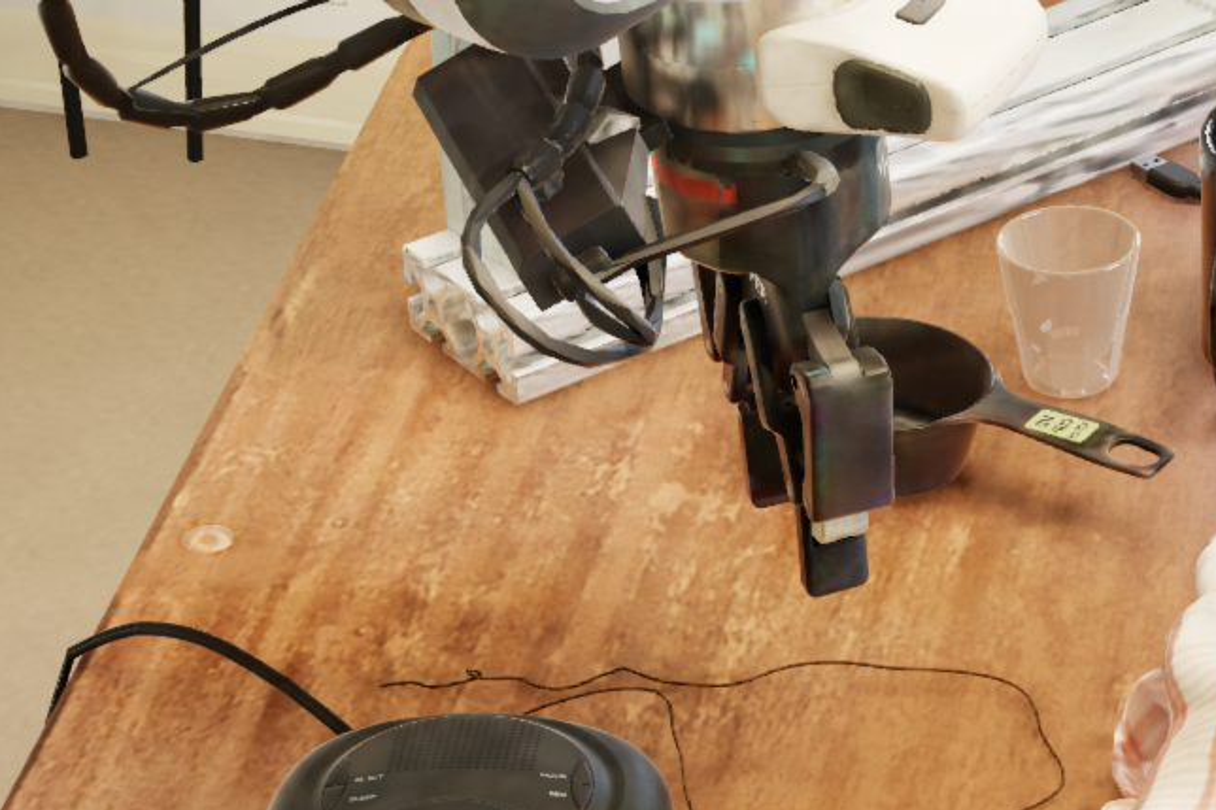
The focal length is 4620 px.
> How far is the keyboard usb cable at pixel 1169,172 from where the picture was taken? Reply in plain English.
Maybe 1.9m.
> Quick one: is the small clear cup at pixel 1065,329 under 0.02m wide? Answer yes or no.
No.
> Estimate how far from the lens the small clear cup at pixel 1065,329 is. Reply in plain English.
I'd estimate 1.7m.
